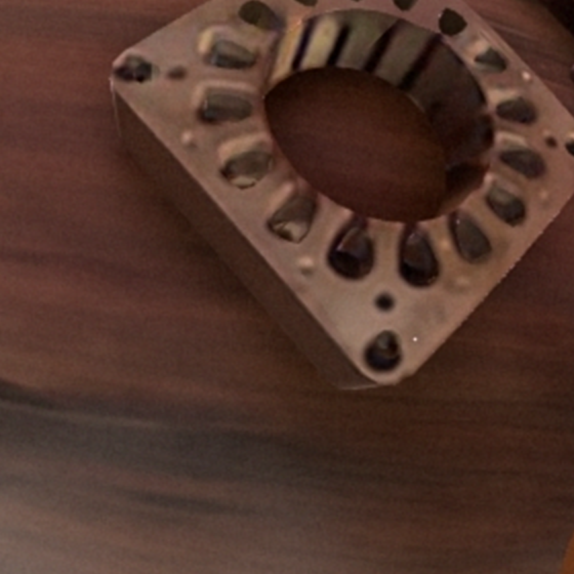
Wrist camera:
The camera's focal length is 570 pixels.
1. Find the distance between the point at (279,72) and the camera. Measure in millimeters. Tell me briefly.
It's about 118 mm away.
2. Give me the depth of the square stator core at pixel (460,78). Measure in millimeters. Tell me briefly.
About 113 mm.
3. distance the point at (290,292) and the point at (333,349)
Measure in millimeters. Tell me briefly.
It's about 12 mm.
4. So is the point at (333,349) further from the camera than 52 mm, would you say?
yes
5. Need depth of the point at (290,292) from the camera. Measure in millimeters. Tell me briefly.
Roughly 93 mm.
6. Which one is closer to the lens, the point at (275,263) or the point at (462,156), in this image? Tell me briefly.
The point at (275,263) is nearer the lens.
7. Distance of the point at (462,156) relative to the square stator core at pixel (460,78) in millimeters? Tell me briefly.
The distance is about 17 mm.
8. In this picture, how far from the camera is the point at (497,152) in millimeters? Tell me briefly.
Somewhere near 105 mm.
